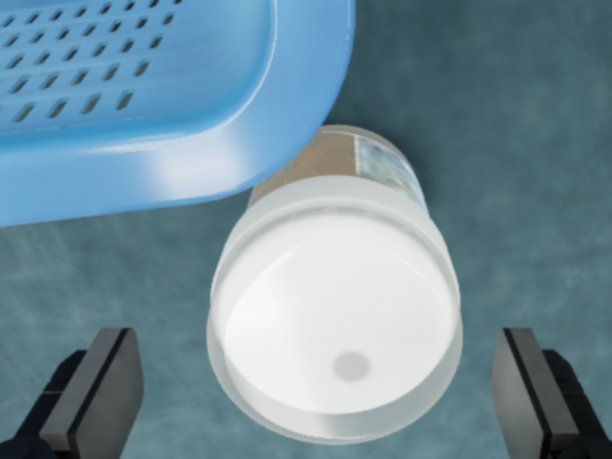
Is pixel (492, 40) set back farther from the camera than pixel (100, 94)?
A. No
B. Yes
B
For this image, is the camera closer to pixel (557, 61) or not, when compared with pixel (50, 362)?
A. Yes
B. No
A
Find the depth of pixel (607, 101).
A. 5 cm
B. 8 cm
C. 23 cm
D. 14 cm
C
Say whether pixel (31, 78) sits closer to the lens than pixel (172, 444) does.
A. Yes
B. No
A
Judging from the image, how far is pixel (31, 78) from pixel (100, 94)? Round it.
3 cm
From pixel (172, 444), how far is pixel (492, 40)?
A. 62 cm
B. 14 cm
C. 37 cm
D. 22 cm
D
